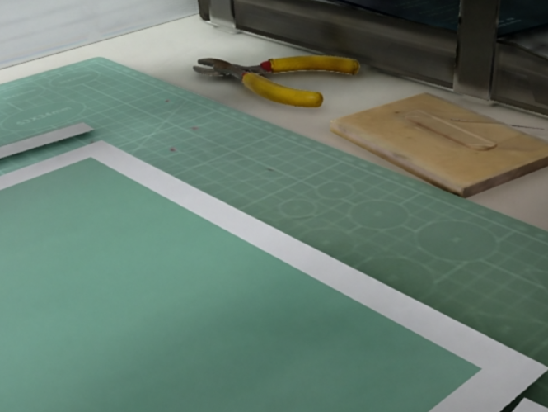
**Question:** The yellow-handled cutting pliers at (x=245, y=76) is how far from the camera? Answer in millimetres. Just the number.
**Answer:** 513

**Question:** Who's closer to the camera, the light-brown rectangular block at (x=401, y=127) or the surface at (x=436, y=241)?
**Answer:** surface at (x=436, y=241)

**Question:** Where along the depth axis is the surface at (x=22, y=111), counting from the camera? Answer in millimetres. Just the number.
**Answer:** 488

